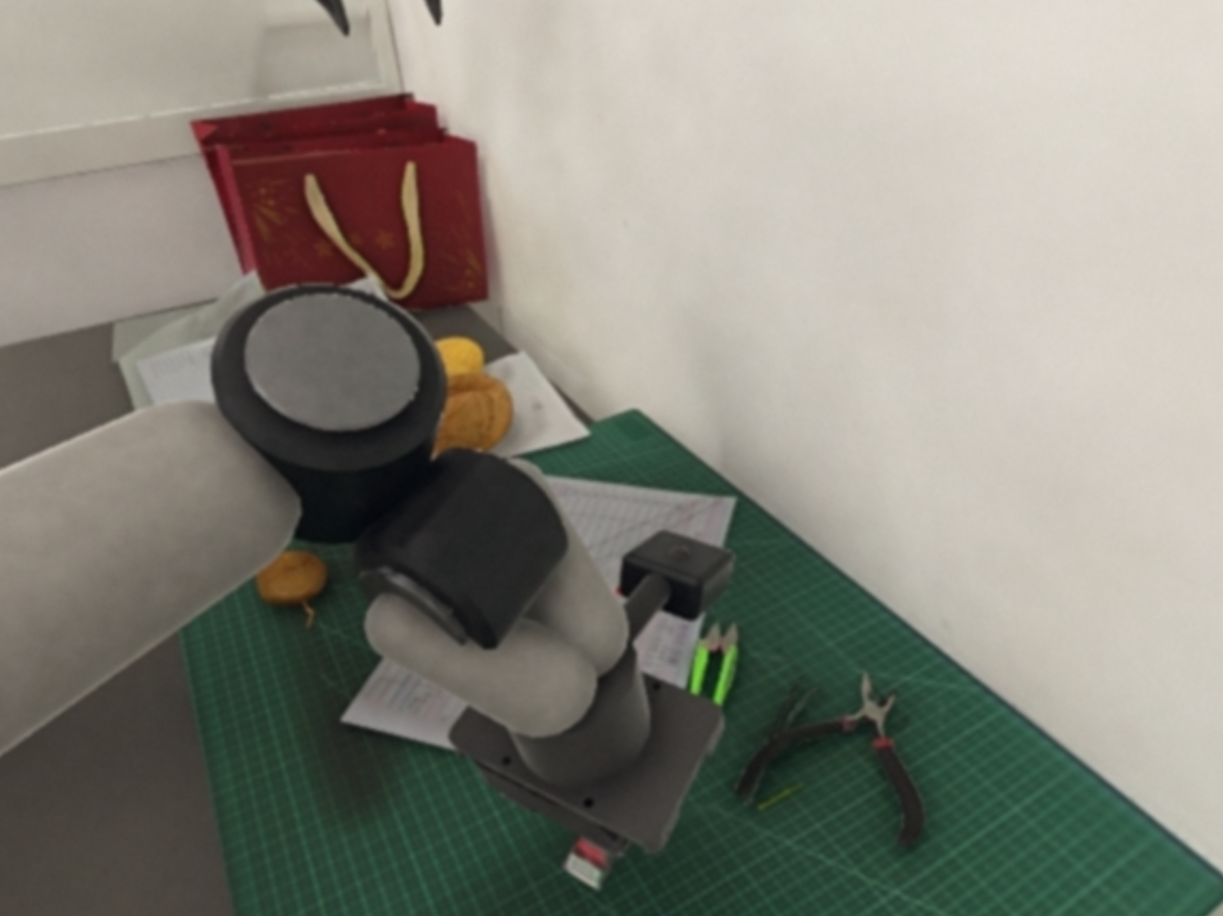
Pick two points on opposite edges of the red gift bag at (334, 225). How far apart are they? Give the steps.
True span ≈ 29.5 cm
Opposite edges: (236, 234), (481, 214)
Apparent span = √((481 - 236)² + (234 - 214)²) = 246 px
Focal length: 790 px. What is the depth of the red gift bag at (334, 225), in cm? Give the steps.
Depth = focal length × true span / apparent span = 790 × 29.5 / 246 = 94.7 cm
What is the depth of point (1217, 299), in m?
0.325
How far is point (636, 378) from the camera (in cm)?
81.8
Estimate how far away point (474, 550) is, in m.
0.242
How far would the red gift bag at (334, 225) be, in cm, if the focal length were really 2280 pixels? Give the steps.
Depth = focal length × true span / apparent span = 2280 × 29.5 / 246 = 273.4 cm
